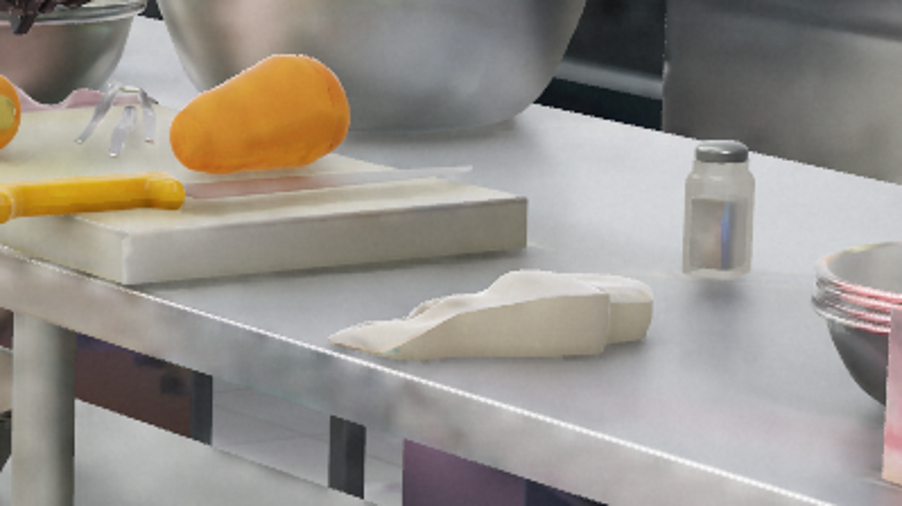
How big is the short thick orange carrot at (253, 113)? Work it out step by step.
Physical size: about 10.8 cm
Edge pixels: (171, 121), (334, 106)
Size in the image = sqrt((334 - 171)^2 + (121 - 106)^2) = 164 px
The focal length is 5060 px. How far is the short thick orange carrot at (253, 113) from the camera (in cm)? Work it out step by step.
Distance from the camera = focal length * physical size / size in the image = 5060 * 10.8 / 164 = 333.2 cm
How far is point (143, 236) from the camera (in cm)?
308.8
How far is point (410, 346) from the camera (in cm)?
287.9
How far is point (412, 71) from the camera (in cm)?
367.5
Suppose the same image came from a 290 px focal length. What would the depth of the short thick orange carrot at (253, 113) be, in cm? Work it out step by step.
Distance from the camera = focal length * physical size / size in the image = 290 * 10.8 / 164 = 19.1 cm
